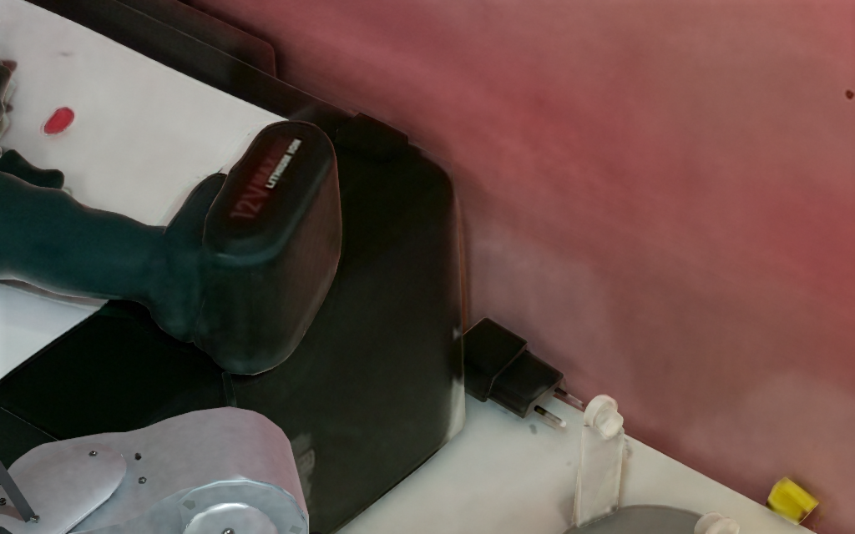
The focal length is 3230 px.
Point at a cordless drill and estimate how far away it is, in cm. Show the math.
Pixel: (242, 250)
Edge pixels: (34, 285), (339, 256)
Size in the image = sqrt((339 - 34)^2 + (285 - 256)^2) = 306 px
Actual size ≈ 13.4 cm
Distance from the camera = focal length * actual size / size in the image = 3230 * 13.4 / 306 = 141.4 cm
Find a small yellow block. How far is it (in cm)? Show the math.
Pixel: (791, 510)
Edge pixels: (780, 515), (800, 488)
Size in the image = sqrt((800 - 780)^2 + (515 - 488)^2) = 34 px
Actual size ≈ 1.6 cm
Distance from the camera = focal length * actual size / size in the image = 3230 * 1.6 / 34 = 152.0 cm
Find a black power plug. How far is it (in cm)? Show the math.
Pixel: (502, 350)
Edge pixels: (501, 407), (533, 353)
Size in the image = sqrt((533 - 501)^2 + (407 - 353)^2) = 63 px
Actual size ≈ 3.1 cm
Distance from the camera = focal length * actual size / size in the image = 3230 * 3.1 / 63 = 158.9 cm
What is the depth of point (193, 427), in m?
1.16
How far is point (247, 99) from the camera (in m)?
1.55
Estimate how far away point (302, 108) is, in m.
1.54
